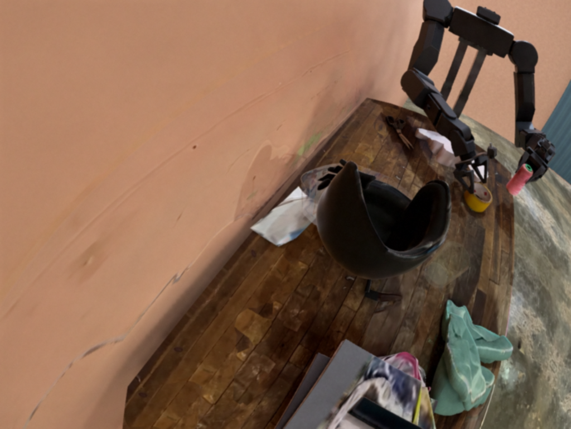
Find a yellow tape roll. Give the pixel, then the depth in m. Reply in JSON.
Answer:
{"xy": [473, 198], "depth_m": 0.719}

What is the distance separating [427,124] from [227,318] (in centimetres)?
103.4

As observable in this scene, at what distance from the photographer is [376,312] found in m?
0.552

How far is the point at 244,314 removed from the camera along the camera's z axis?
1.780 feet

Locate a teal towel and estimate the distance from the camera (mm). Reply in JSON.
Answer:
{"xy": [472, 342], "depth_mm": 459}

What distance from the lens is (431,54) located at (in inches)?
32.66

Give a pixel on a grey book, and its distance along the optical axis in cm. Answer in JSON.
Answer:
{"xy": [329, 401], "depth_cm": 36.7}

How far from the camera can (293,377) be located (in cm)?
46.9

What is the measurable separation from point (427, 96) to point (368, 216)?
2.197ft

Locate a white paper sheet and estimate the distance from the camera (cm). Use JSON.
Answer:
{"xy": [280, 220], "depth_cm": 68.2}

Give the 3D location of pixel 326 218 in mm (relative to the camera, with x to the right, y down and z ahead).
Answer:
(73, 7, 484)

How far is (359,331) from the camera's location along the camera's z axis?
52.7cm

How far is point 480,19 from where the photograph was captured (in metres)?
0.672

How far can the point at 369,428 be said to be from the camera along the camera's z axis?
1.094ft

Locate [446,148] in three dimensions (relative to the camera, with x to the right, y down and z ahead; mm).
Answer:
(570, -232, 840)

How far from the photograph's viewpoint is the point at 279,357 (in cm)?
49.2

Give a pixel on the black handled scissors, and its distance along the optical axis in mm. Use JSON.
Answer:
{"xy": [392, 118], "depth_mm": 980}

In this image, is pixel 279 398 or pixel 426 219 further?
pixel 426 219

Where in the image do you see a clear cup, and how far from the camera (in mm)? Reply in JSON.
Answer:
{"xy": [448, 256], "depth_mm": 589}

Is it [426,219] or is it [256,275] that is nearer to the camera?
[426,219]

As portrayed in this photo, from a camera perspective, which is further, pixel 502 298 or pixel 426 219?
pixel 502 298

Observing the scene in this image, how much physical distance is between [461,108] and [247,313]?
1307 mm

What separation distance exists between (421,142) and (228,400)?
1008 millimetres
